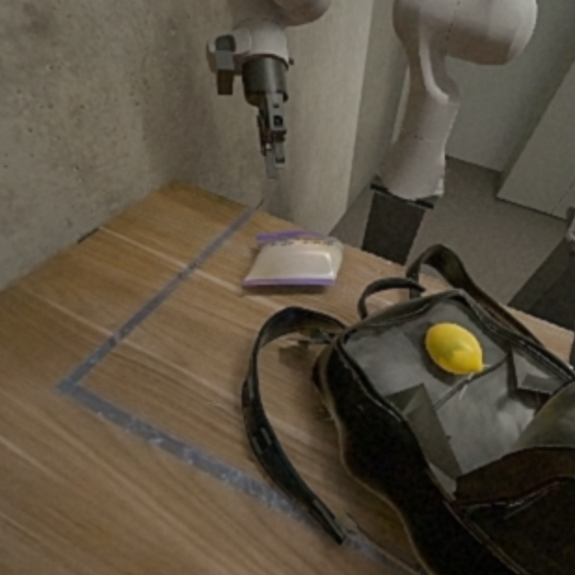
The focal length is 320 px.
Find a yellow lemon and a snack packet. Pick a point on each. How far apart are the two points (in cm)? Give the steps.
Yellow lemon: at (460, 354), depth ≈ 39.5 cm
Snack packet: at (300, 254), depth ≈ 57.6 cm
Gap across the image ≈ 26.5 cm
Depth gap = 57.6 − 39.5 = 18.1 cm
Total distance = √(gap across the image² + depth gap²) = √(26.5² + 18.1²) = 32.1 cm
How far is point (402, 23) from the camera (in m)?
0.597
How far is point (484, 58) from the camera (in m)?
0.581
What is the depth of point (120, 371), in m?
0.468
